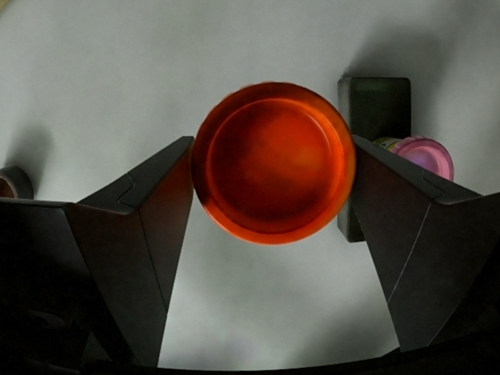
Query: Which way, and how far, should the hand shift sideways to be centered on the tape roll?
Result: 0.202 m to the left
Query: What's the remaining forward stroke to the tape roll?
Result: 0.098 m
